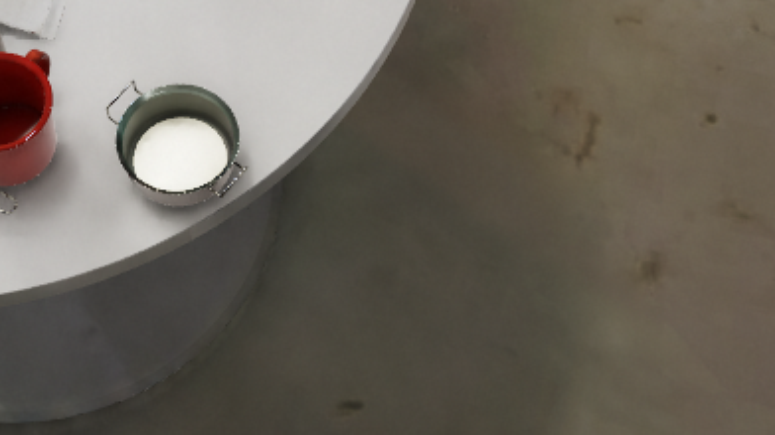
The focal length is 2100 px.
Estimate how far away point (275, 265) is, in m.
2.485
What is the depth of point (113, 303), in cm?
243.2
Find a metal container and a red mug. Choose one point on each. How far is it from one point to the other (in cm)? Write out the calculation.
Metal container: at (188, 141), depth ≈ 174.1 cm
Red mug: at (4, 135), depth ≈ 173.6 cm
Gap across the image ≈ 15.2 cm
Depth gap = 174.1 - 173.6 = 0.5 cm
Straight-line distance = sqrt(gap across the image^2 + depth gap^2) = sqrt(15.2^2 + 0.5^2) = 15.2 cm
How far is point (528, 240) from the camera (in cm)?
251.1
